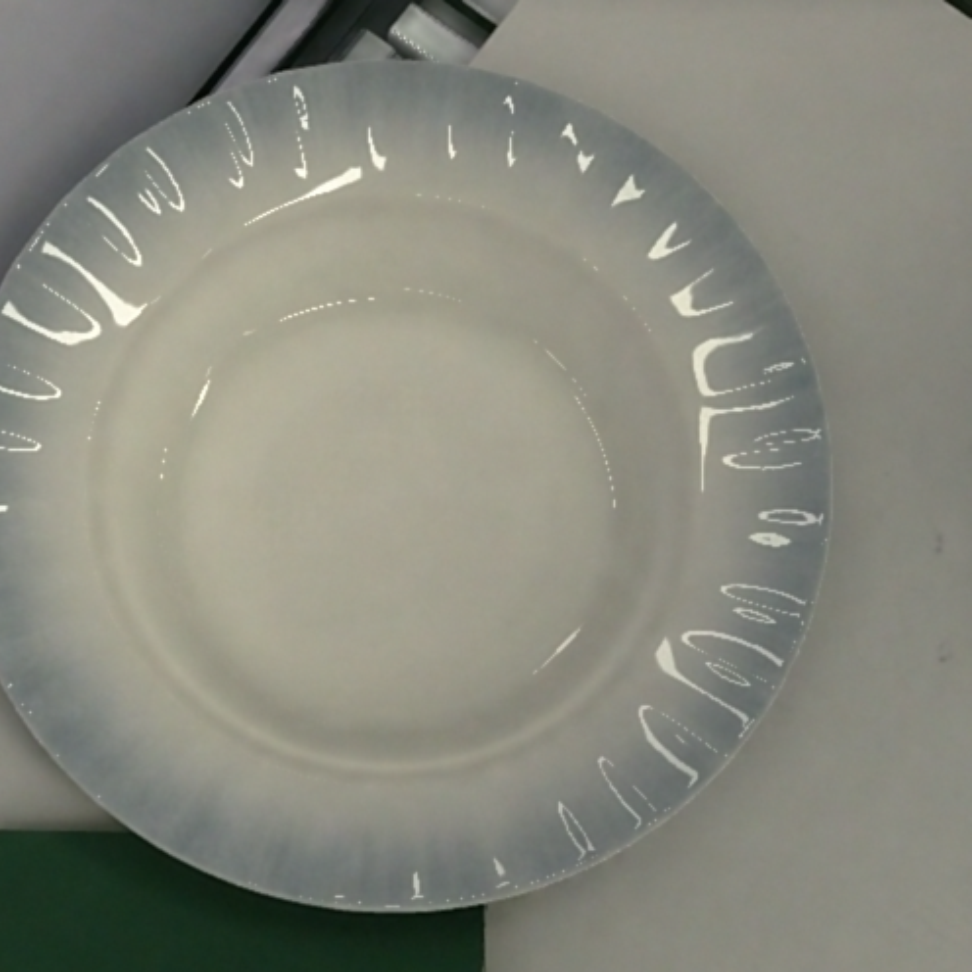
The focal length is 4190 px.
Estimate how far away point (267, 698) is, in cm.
101.9
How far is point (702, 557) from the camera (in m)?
1.000
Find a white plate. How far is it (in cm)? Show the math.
Pixel: (347, 359)
Opposite edges: (390, 61), (390, 911)
Span in pixels = 911 − 61 = 850 px
Real span ≈ 20.9 cm
Depth = focal length × real span ÷ span in pixels = 4190 × 20.9 ÷ 850 = 103.0 cm
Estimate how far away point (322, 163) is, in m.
1.021
